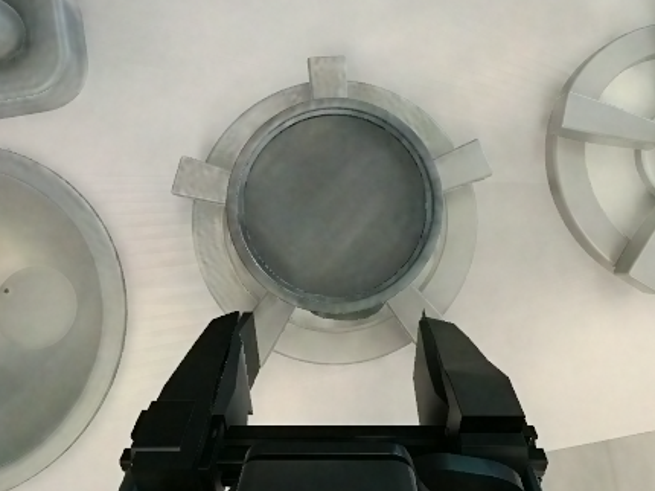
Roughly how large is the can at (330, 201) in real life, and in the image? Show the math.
Physical span ≈ 6.5 cm
Endpoints: (257, 128), (411, 281)
Span in pixels = sqrt((411 - 257)^2 + (281 - 128)^2) = 217 px
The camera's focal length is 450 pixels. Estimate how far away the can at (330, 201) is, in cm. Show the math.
Depth = focal length * physical span / span in pixels = 450 * 6.5 / 217 = 13.5 cm
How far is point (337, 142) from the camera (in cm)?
13.9
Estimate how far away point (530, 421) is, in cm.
20.6
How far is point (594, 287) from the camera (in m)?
0.212
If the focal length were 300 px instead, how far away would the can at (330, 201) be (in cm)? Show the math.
Depth = focal length * physical span / span in pixels = 300 * 6.5 / 217 = 9.0 cm
